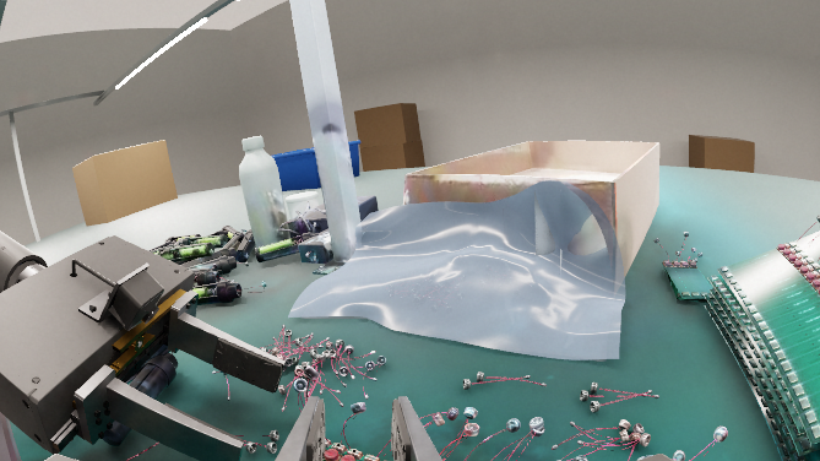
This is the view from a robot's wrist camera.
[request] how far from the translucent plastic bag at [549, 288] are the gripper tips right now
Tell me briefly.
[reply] Around 23.3 cm to the translucent plastic bag.
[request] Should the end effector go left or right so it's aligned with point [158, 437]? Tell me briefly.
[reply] left
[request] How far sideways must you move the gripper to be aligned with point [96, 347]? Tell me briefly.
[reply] Should be 13.5 cm to the left.
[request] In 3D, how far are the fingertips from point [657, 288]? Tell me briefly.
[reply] Close to 34.3 cm.
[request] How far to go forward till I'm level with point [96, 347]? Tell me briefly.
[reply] Roughly 0.7 cm ahead of the tips.
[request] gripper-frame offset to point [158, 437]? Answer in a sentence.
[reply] Shift 10.2 cm to the left, 1.9 cm down and 0.8 cm forward.
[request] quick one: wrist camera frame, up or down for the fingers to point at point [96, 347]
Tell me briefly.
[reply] Up, in the image.
